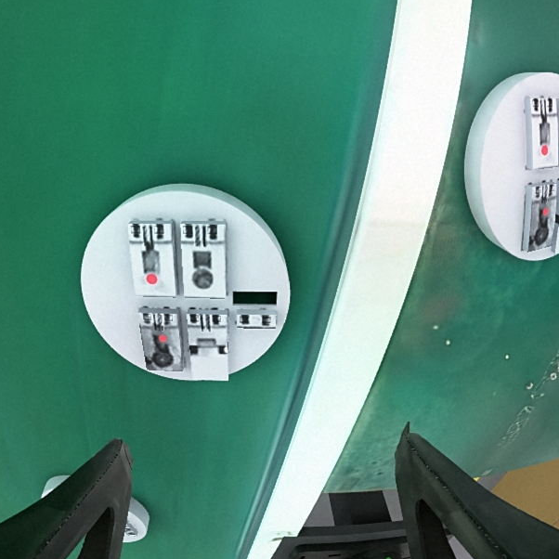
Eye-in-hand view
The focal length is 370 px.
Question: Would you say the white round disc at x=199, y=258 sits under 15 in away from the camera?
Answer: yes

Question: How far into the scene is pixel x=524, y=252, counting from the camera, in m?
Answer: 0.176 m

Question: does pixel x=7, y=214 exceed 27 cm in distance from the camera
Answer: no

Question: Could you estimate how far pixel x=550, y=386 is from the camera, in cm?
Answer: 25.5 cm

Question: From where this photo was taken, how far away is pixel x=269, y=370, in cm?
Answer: 21.9 cm

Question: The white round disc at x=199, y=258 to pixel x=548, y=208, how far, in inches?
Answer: 7.2 in

